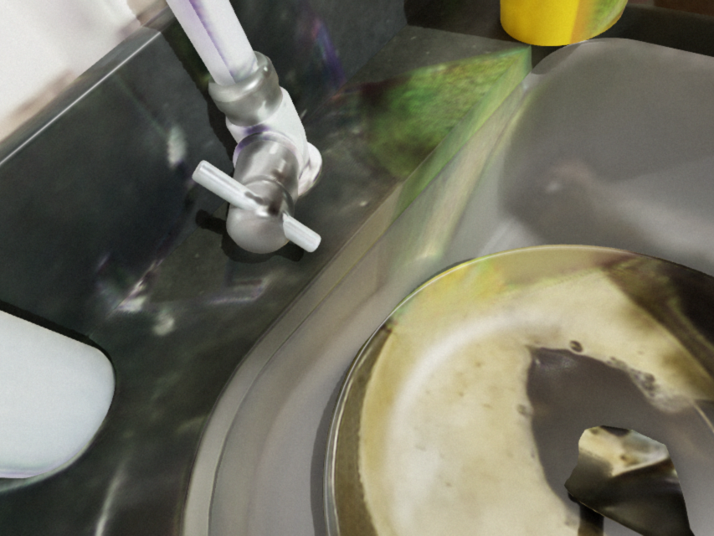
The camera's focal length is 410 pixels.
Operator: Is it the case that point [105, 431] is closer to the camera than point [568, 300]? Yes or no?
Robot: Yes.
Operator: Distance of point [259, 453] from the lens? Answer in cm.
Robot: 21.8 cm.
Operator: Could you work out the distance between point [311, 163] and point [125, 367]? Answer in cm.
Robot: 14.5 cm.
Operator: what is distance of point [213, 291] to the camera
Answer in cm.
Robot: 21.0 cm.
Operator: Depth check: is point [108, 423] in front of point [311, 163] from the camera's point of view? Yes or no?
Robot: Yes.
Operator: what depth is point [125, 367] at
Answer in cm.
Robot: 20.1 cm.
